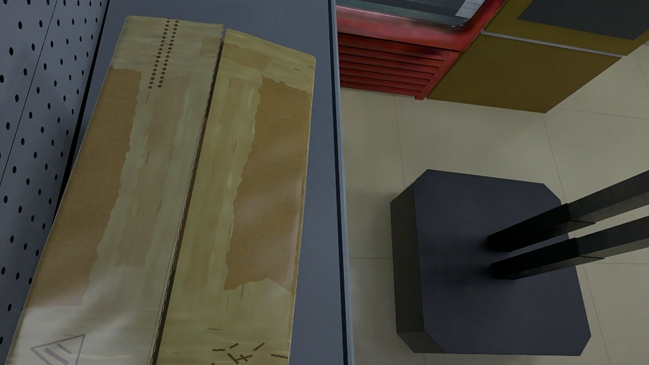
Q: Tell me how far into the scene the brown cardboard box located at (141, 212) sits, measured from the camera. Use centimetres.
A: Around 24.1cm.
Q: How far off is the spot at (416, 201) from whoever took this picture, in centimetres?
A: Around 136.4cm.
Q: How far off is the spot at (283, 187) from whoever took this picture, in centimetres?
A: Around 27.6cm.
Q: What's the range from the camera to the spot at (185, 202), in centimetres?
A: Around 24.7cm.
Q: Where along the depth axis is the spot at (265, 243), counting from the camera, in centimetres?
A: Around 25.8cm.
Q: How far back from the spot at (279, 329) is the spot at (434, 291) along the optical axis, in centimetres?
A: Around 101.5cm.
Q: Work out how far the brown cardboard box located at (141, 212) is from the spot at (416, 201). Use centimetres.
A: Around 120.1cm.
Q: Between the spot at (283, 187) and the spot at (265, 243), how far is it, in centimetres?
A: Around 4.1cm.
